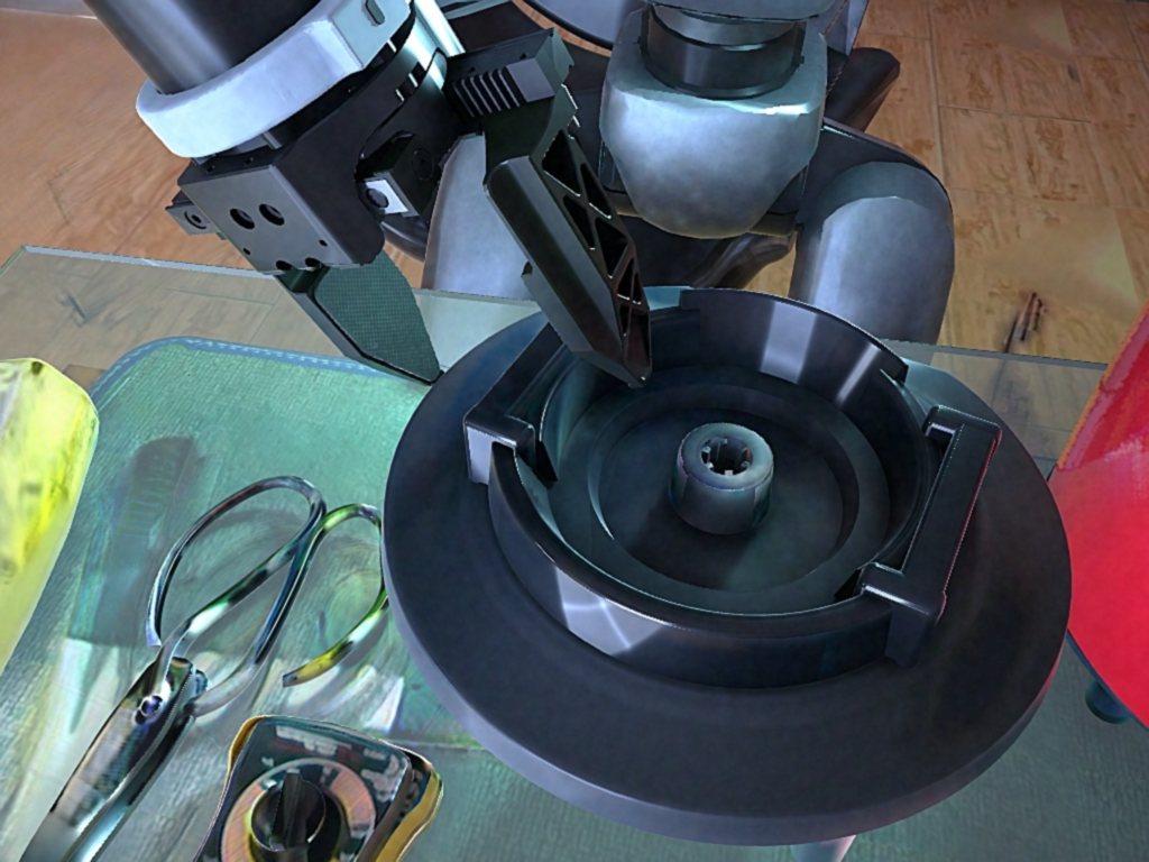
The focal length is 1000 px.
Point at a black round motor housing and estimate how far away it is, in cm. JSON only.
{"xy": [820, 547], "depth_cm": 26.1}
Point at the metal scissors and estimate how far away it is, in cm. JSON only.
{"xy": [94, 818], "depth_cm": 34.1}
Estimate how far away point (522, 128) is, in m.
0.207
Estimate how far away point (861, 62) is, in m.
1.189
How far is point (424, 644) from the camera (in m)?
0.237
